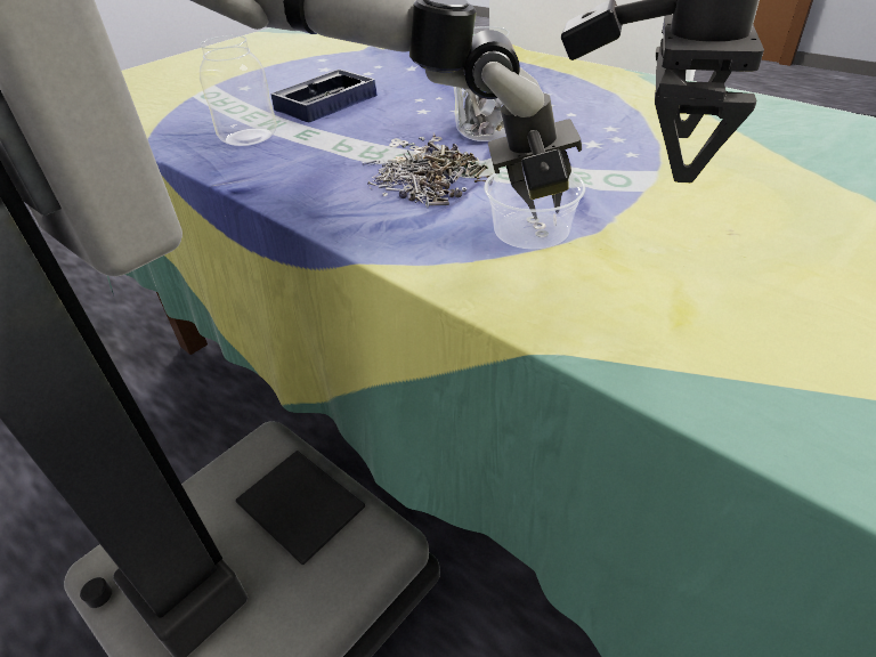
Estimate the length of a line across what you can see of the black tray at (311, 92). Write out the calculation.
Physical size ≈ 19.4 cm
Edge pixels: (279, 111), (371, 78)
Apparent size = √((371 - 279)² + (111 - 78)²) = 98 px
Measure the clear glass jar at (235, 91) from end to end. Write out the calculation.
Physical size ≈ 17.7 cm
Edge pixels: (222, 36), (249, 144)
Apparent size = √((249 - 222)² + (144 - 36)²) = 111 px
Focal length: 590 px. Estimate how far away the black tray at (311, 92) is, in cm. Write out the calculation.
Distance = focal length · physical size / apparent size = 590 · 19.4 / 98 = 116.8 cm
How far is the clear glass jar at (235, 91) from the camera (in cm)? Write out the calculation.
Distance = focal length · physical size / apparent size = 590 · 17.7 / 111 = 94.1 cm
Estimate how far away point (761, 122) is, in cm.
99.9
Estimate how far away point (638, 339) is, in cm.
60.6
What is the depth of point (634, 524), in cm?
61.6
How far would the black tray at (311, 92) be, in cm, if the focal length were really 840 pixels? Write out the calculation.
Distance = focal length · physical size / apparent size = 840 · 19.4 / 98 = 166.3 cm
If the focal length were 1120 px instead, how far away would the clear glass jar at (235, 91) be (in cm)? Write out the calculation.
Distance = focal length · physical size / apparent size = 1120 · 17.7 / 111 = 178.6 cm
